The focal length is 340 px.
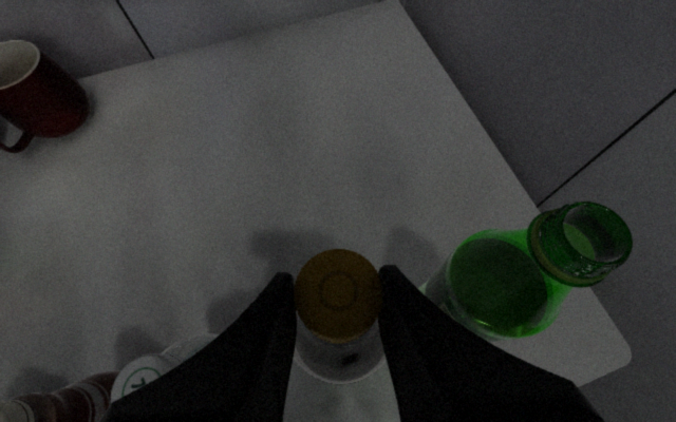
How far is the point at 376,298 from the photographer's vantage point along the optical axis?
11.0 centimetres

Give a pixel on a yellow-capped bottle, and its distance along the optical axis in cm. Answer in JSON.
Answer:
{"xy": [330, 288], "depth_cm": 11.2}

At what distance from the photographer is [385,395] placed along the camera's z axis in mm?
311

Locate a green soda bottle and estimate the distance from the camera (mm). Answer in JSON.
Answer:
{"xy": [542, 275], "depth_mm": 139}

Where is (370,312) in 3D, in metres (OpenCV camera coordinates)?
(0.010, 0.033, 0.108)

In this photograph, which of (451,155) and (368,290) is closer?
(368,290)

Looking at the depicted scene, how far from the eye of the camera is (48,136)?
42.5 cm

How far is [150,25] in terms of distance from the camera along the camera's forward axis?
458 mm

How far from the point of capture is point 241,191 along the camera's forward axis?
404 mm

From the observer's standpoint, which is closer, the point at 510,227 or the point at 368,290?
the point at 368,290

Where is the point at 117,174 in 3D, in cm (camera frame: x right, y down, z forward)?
(-27.4, -4.5, 41.7)

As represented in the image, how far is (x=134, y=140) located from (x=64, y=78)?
0.101 metres

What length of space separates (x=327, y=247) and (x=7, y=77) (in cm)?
45.3

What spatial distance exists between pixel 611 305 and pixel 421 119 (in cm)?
31.0

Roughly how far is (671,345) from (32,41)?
81.0cm

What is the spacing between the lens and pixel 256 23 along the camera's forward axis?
505 mm

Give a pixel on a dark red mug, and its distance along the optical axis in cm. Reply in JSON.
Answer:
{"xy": [50, 114], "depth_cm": 40.2}

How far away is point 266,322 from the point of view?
0.278 feet

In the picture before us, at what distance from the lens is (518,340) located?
0.329 metres

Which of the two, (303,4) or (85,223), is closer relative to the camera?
(85,223)
